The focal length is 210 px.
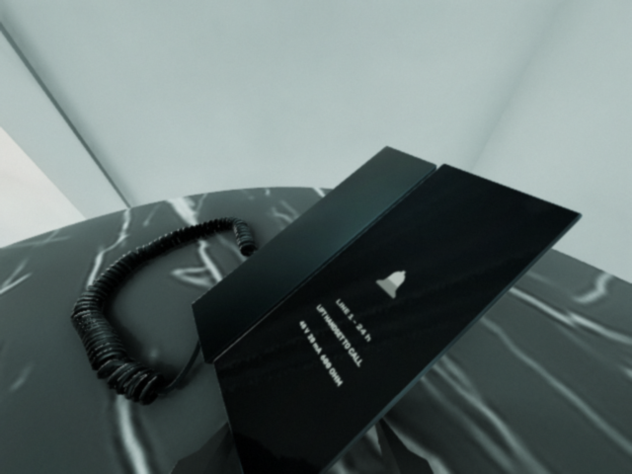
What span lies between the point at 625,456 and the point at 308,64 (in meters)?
0.560

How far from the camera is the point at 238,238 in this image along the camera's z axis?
214mm

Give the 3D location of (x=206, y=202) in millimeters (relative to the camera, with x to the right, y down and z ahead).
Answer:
(-153, -48, 290)

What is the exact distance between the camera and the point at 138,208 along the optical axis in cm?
28.0

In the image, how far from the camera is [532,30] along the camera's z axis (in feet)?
1.375

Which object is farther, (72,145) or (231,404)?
(72,145)

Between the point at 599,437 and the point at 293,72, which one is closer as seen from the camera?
the point at 599,437

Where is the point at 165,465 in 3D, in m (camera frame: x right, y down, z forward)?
(-0.079, 0.119, 0.108)

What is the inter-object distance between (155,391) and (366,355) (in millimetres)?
126

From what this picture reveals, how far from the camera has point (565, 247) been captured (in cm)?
42.6

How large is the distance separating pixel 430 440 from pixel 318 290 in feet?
0.335

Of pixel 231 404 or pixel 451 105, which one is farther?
pixel 451 105

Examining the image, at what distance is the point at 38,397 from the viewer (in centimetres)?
12.9

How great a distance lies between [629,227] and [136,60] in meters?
0.876

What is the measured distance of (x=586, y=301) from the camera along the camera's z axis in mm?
175

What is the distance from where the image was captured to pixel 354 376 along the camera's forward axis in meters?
0.093

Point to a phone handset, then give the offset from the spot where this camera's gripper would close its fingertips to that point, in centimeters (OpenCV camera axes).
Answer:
[325, 229], offset (1.2, -10.4, 2.3)

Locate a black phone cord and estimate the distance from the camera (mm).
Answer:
[92,338], 141 mm

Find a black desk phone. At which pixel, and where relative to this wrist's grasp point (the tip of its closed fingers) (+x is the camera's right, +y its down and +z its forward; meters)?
(452, 276), offset (0.072, -0.080, -0.016)

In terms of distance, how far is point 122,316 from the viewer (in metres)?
0.168
